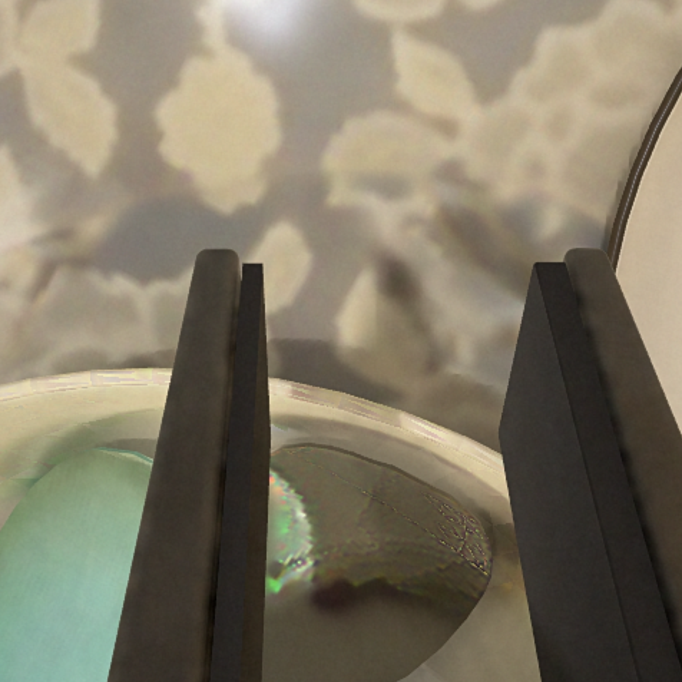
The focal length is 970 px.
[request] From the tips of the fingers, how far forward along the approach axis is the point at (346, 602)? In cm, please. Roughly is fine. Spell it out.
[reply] four centimetres
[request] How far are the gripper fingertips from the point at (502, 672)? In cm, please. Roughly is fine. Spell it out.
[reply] fifteen centimetres
